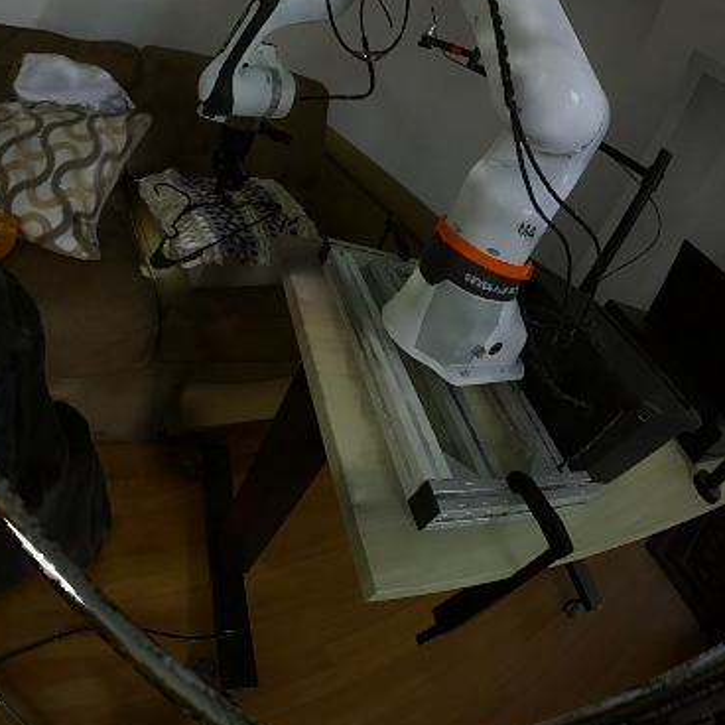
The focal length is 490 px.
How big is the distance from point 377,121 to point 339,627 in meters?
1.966

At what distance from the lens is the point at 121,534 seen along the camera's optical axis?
0.984 metres

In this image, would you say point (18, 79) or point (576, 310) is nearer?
point (576, 310)

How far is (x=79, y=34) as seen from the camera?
1.107 meters

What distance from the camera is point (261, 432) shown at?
1.418 meters

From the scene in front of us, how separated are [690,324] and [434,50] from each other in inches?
64.89

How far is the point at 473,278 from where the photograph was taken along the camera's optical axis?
531 mm

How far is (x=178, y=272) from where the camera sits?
40.96 inches

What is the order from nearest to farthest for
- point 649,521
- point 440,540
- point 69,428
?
1. point 440,540
2. point 649,521
3. point 69,428

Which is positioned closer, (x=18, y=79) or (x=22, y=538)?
(x=22, y=538)

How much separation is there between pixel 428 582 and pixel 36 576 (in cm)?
86.7

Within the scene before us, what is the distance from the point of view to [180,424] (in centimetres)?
122.3

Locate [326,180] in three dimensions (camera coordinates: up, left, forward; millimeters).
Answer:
(664, 124, 1685)

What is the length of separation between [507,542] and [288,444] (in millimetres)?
341

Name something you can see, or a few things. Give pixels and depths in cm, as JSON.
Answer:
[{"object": "wavy patterned pillow", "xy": [65, 172], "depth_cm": 85.6}, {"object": "white cloth", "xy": [93, 89], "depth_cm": 95.2}]

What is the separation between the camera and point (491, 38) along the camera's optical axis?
1.350 feet

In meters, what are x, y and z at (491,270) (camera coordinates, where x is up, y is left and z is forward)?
(0.098, -0.146, 0.525)

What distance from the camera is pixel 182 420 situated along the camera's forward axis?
3.987ft
